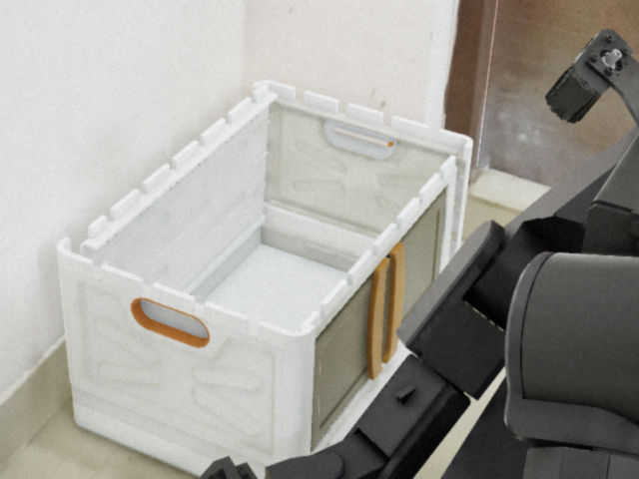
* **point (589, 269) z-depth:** 3 ft
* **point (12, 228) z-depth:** 5 ft
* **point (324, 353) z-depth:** 5 ft
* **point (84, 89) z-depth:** 5 ft
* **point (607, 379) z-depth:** 3 ft
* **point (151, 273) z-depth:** 6 ft
